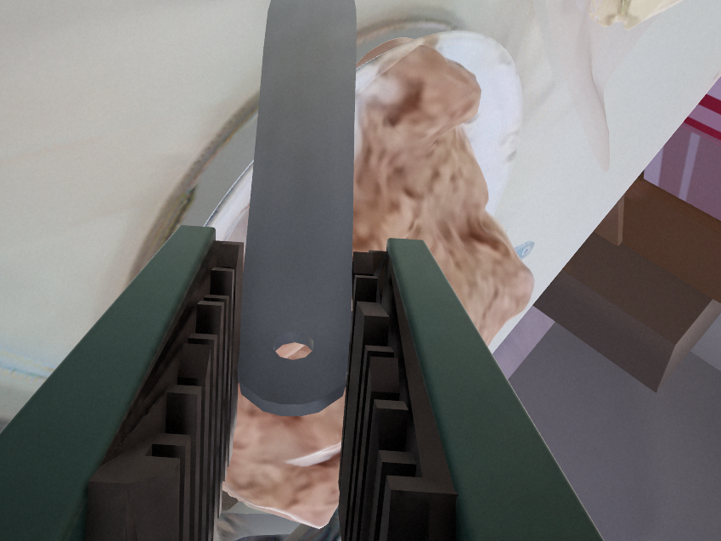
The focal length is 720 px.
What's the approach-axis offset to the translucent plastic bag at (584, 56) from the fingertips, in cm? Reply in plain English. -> About 28.5cm, forward only.
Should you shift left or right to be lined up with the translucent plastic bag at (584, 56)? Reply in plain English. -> From what I can see, right.
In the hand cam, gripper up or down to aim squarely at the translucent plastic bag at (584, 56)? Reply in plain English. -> Direction: up.
